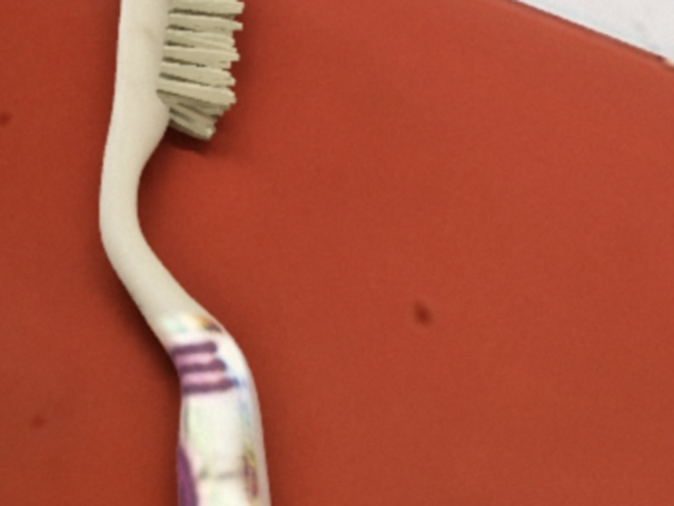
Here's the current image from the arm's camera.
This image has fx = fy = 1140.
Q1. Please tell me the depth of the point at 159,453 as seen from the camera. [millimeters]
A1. 148 mm

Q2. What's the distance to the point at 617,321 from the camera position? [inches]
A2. 6.2 in

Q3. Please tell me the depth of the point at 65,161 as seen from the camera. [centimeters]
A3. 16.7 cm

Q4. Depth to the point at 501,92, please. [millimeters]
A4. 173 mm

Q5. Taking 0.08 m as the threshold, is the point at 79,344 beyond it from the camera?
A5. yes

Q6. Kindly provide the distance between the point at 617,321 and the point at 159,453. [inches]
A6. 2.5 in

